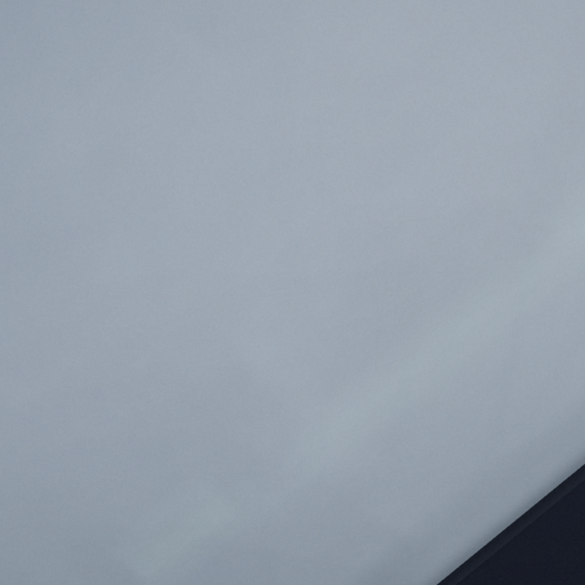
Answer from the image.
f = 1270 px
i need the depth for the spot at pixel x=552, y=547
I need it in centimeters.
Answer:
11.7 centimeters
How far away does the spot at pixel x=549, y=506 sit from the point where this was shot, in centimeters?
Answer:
11.9 centimeters
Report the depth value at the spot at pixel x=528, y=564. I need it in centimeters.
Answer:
11.7 centimeters
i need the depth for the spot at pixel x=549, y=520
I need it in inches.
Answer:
4.7 inches
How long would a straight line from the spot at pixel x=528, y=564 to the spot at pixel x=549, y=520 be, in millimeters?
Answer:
5 millimeters
